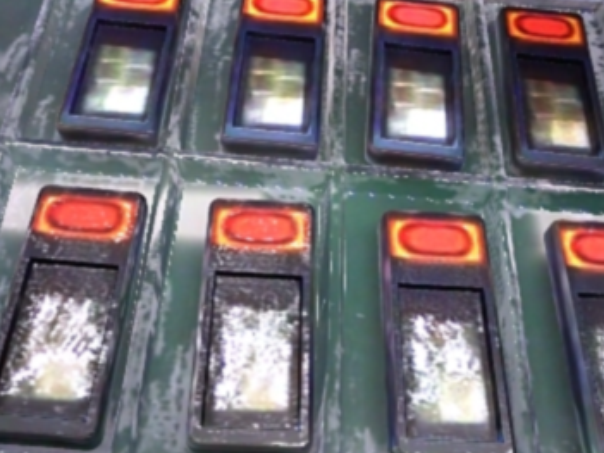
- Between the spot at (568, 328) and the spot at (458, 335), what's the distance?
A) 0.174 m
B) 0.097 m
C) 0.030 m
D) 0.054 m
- D) 0.054 m
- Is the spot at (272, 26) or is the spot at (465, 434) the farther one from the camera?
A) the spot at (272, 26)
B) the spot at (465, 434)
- A) the spot at (272, 26)
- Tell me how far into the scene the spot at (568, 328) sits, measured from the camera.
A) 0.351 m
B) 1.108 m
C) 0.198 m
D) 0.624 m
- A) 0.351 m
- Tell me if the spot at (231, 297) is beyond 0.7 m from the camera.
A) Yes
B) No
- B) No
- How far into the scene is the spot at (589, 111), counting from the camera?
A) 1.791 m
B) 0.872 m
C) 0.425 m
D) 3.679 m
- C) 0.425 m
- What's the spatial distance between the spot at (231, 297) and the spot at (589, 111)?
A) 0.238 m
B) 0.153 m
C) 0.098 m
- A) 0.238 m
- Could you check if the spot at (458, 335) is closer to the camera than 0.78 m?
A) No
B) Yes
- B) Yes
